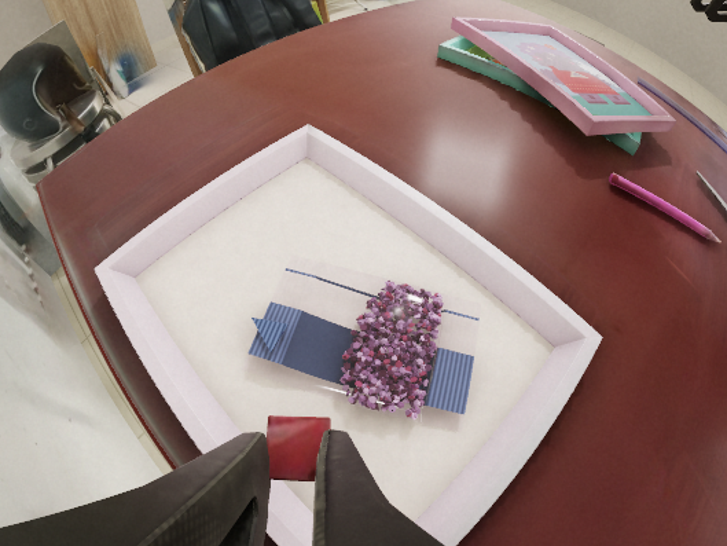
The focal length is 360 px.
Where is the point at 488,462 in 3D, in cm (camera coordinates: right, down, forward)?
(4.3, 6.2, 10.5)

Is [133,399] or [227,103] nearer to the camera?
[133,399]

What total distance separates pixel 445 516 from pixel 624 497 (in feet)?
0.275

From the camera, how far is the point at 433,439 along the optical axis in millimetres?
115

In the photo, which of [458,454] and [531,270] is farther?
[531,270]

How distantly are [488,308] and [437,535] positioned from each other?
0.089 metres

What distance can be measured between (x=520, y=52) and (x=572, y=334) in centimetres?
26.6

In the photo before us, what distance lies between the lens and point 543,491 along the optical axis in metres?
0.107

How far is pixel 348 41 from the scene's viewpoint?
295mm

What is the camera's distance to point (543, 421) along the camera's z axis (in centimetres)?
10.9

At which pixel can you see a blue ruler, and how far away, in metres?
(680, 109), 0.296 metres

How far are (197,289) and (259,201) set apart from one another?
0.178 ft

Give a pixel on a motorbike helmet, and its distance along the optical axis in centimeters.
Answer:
(19, 106), 46.7 centimeters

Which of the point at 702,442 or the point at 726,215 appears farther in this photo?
the point at 726,215

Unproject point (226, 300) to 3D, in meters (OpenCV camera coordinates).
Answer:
(-0.057, 0.011, 0.142)

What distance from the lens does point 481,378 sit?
5.00 inches

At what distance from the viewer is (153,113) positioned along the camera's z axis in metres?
0.234

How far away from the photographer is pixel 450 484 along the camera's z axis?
0.345ft

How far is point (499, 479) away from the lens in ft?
0.323
